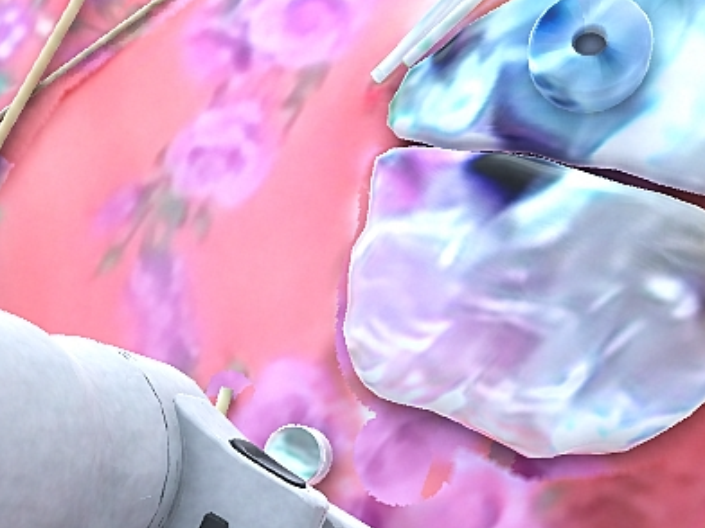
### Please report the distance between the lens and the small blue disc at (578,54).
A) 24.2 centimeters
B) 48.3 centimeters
B) 48.3 centimeters

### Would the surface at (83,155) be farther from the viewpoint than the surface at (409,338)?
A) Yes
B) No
A) Yes

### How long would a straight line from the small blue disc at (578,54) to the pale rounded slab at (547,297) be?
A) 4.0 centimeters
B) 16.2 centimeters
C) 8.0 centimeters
B) 16.2 centimeters

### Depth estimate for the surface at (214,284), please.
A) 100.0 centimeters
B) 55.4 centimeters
B) 55.4 centimeters

